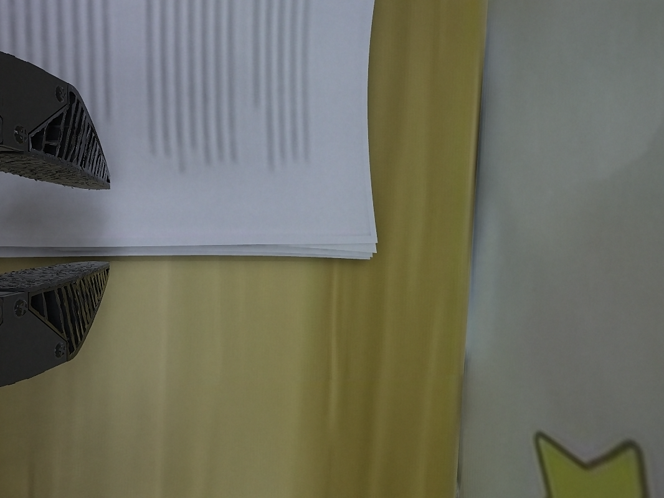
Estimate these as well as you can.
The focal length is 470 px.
In the wrist camera view, aligning the jaws with the surface at <9, 254> takes a move of five centimetres to the left and one centimetre down.
Relative to where the gripper currently aims, the surface at <308, 23> lies nine centimetres to the right and ten centimetres up.
The surface at <456, 405> is positioned to the gripper's right.
In camera coordinates, the surface at <456, 405> has a depth of twenty-nine centimetres.
From the lens, the surface at <308, 23> is about twenty-four centimetres away.
To be aimed dead at the surface at <456, 405>, I should move in my camera view down.
